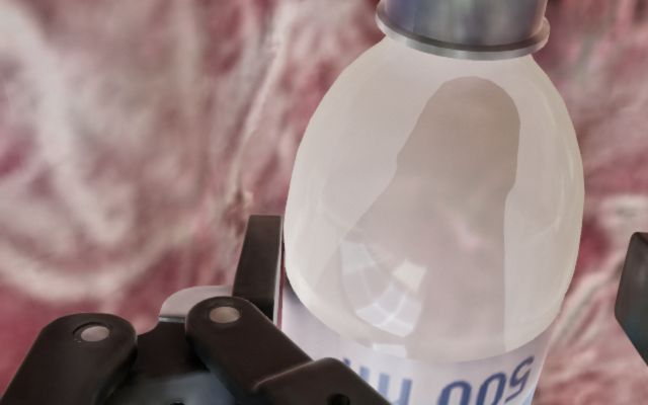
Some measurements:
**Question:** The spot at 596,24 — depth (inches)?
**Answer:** 5.9in

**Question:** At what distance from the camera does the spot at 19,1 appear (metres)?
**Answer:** 0.112m

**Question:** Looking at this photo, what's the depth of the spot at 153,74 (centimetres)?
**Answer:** 14.1cm

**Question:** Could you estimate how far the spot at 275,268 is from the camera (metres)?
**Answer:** 0.135m

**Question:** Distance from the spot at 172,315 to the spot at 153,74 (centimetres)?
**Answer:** 4.6cm

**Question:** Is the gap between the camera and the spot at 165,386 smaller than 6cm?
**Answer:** no

